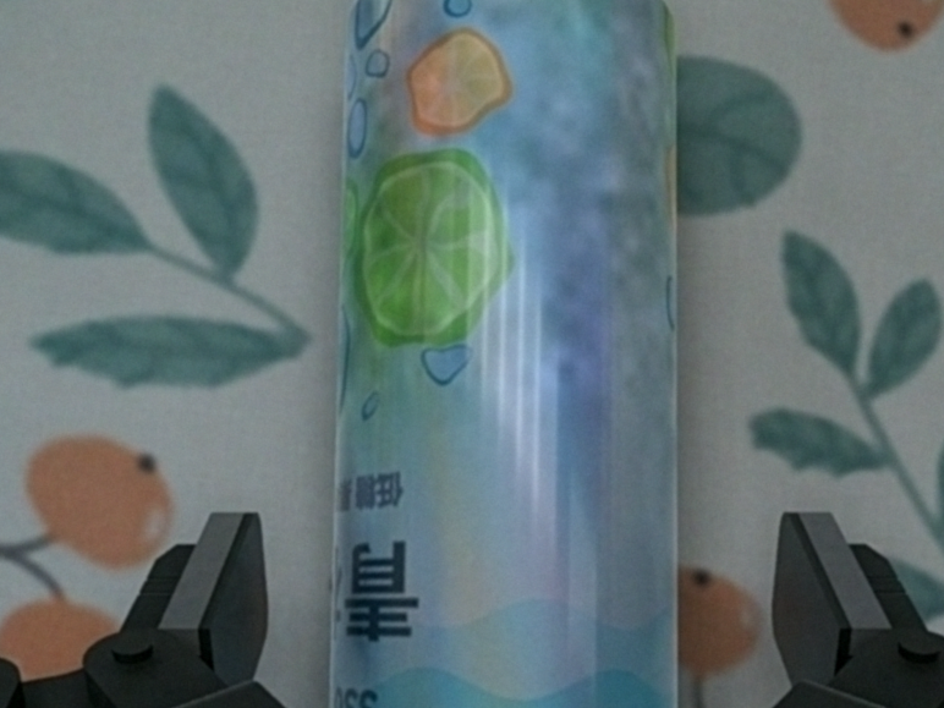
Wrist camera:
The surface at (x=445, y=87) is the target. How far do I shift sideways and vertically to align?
Left: 0.011 meters, then up: 0.069 meters
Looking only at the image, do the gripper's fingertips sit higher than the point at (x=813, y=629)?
Yes
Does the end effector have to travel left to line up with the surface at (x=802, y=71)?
No
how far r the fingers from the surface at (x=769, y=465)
0.062 meters
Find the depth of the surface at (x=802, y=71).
0.253 meters
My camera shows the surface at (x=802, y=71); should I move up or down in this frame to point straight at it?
Up
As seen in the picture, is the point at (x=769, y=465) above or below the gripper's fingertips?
Above
